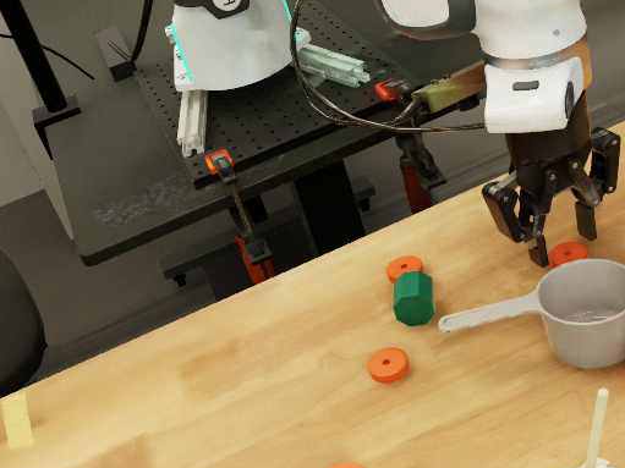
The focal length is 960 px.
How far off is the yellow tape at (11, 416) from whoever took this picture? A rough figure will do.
97 cm.

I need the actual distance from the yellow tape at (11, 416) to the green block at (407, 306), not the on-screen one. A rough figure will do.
41 cm.

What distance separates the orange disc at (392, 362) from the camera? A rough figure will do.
86 cm.

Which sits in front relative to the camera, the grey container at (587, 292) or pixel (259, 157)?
The grey container at (587, 292).

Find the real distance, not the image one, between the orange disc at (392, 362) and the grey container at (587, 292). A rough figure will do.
18 cm.

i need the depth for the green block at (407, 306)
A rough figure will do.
90 cm.

